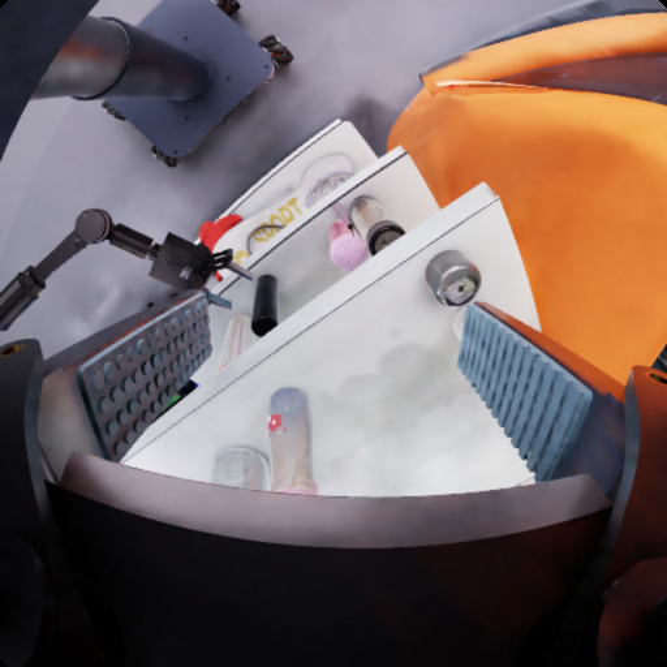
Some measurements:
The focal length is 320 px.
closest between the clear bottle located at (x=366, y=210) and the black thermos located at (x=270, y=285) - the clear bottle
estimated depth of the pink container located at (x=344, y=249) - 24.2 in
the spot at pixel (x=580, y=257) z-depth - 14.8 in
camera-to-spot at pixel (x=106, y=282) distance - 54.6 in
